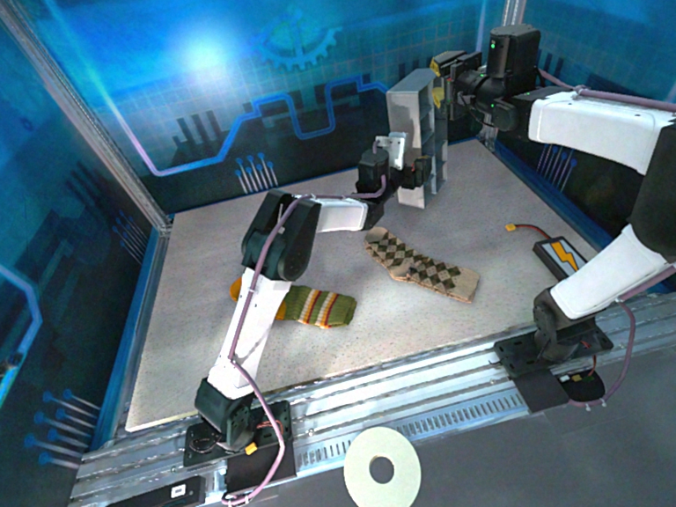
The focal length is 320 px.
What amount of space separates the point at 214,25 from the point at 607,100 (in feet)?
2.79

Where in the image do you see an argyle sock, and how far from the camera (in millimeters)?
(434,276), 776 millimeters

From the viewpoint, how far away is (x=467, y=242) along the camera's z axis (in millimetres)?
846

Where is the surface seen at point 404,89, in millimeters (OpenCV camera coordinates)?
(147, -364, 720)

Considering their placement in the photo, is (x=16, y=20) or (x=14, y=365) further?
(x=16, y=20)

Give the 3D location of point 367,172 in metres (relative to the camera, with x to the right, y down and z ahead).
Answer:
(0.059, -0.164, 0.652)

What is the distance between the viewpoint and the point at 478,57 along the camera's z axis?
582 millimetres

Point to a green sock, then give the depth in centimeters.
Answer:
[326, 314], 75.1 centimeters

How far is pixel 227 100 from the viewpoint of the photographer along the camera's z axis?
3.063 feet

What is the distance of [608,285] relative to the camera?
0.43 metres

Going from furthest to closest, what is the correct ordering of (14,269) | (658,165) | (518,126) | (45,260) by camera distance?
1. (45,260)
2. (14,269)
3. (518,126)
4. (658,165)

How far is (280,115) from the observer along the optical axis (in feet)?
3.26

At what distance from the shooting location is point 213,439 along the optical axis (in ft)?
1.77

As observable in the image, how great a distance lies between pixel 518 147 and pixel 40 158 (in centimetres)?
129.8

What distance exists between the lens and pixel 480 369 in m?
0.64

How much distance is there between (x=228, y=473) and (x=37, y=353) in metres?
0.41

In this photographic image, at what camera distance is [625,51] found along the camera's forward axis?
661 mm

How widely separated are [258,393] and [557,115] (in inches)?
21.94

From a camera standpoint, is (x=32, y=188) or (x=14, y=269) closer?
(x=14, y=269)

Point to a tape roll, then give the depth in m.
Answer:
(407, 484), 0.506 m
